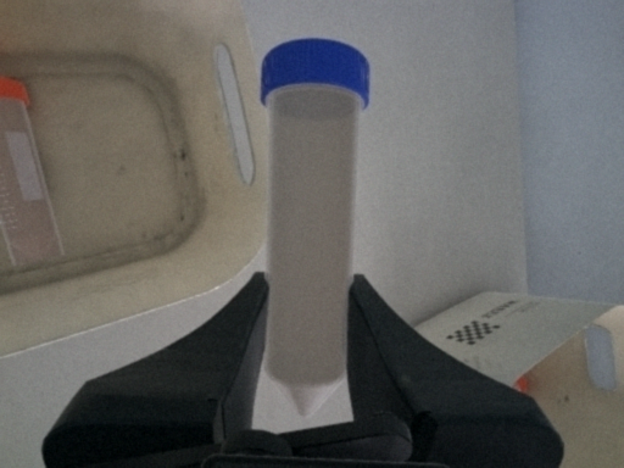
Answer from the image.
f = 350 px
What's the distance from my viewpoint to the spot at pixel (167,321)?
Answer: Depth: 11.6 inches.
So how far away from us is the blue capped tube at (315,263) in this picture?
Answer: The blue capped tube at (315,263) sits about 4.0 inches away.
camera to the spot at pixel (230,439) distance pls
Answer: Looks like 1.6 inches.
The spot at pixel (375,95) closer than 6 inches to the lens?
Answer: no
